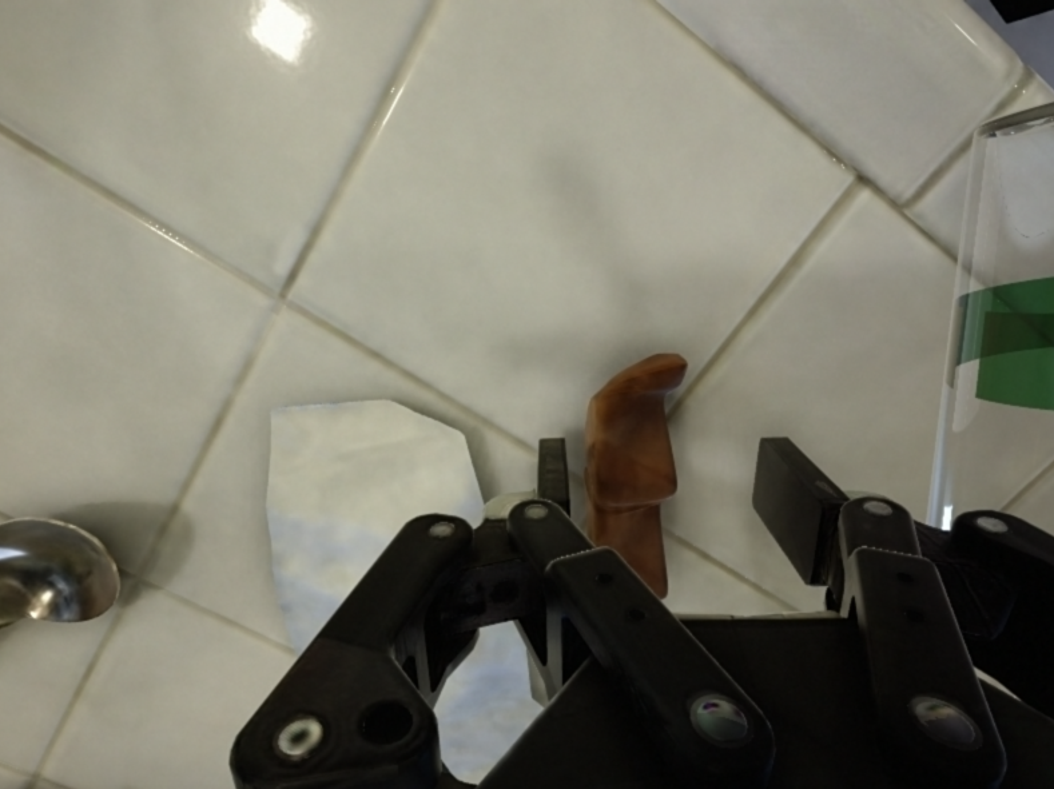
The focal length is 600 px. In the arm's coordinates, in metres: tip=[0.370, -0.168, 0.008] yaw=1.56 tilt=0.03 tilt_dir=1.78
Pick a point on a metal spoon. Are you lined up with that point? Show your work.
Metal spoon: pixel (39, 558)
Going straight down, the gripper lands at: (646, 442)
Error right in the image ≈ -0.195 m
Error up in the image ≈ -0.034 m
Image right, in the arm's axes = (cos(yaw), sin(yaw)) = (cos(1.56), sin(1.56)) = (0.011, 1.000)
Image up, in the arm's axes = (-sin(yaw), cos(yaw)) = (-1.000, 0.011)
Move = error right × image right + error up × image up = -0.195 × (0.011, 1.000) + (-0.034) × (-1.000, 0.011) = (0.032, -0.195) m
New position = tip + move = (0.370, -0.168) + (0.032, -0.195) = (0.402, -0.363) m
Distance to move = √(0.032² + (-0.195)²) = 0.198 m
Lined up (within 0.02 m)? 0.198 ≥ 0.02, so no
